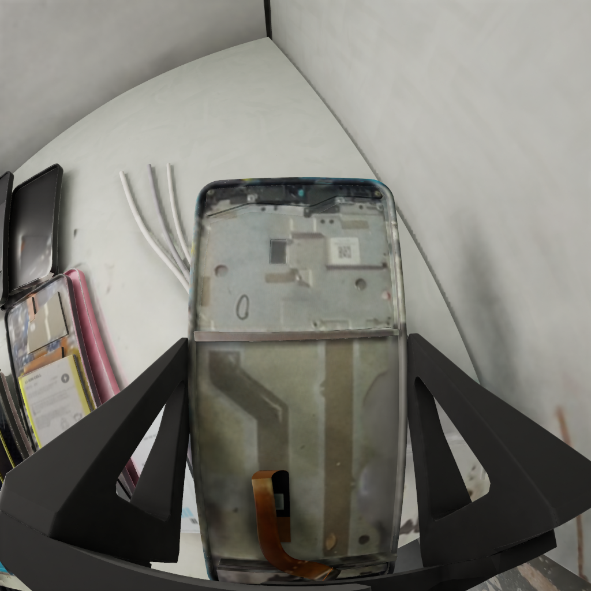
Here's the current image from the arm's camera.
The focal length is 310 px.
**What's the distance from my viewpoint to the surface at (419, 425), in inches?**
Approximately 3.4 inches.

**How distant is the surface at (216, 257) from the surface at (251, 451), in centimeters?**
Around 7.0 centimeters.

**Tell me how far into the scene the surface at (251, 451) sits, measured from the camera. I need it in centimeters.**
About 9.7 centimeters from the camera.

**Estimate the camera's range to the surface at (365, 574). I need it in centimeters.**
Close to 8.7 centimeters.

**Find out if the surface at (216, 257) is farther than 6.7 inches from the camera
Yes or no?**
no

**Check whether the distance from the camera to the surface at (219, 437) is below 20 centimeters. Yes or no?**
yes

